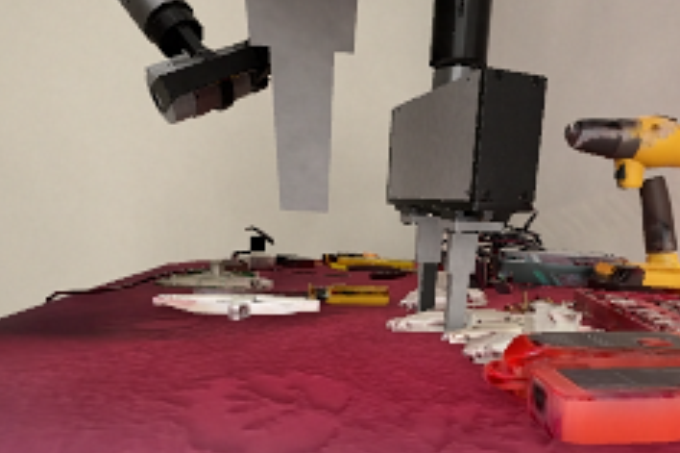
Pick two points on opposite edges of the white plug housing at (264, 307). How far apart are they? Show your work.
Physical span ~ 11.1 cm
Opposite edges: (176, 307), (319, 307)
Apparent span = 319 - 176 = 143 px
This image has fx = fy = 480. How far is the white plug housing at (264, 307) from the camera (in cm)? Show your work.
Depth = focal length * physical span / apparent span = 480 * 11.1 / 143 = 37.3 cm
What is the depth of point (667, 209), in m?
0.53
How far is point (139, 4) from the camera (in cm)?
56.3
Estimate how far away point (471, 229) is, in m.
0.32
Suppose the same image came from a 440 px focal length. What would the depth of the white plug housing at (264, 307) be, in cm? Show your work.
Depth = focal length * physical span / apparent span = 440 * 11.1 / 143 = 34.2 cm
